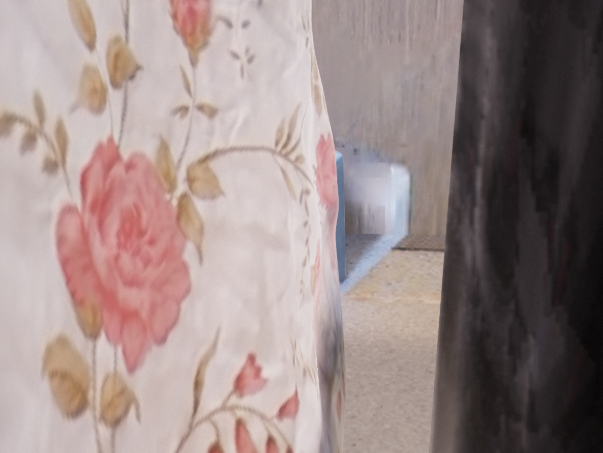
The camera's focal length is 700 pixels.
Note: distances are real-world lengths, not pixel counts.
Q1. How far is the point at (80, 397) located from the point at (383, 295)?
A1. Roughly 168.1 cm

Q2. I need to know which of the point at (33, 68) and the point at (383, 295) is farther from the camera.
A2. The point at (383, 295)

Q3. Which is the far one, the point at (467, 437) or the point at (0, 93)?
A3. The point at (467, 437)

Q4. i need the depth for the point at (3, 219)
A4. Roughly 17.5 cm

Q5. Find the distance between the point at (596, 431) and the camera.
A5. Roughly 17.8 cm

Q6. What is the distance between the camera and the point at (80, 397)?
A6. Roughly 20.8 cm

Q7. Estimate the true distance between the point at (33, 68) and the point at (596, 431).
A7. Roughly 18.0 cm

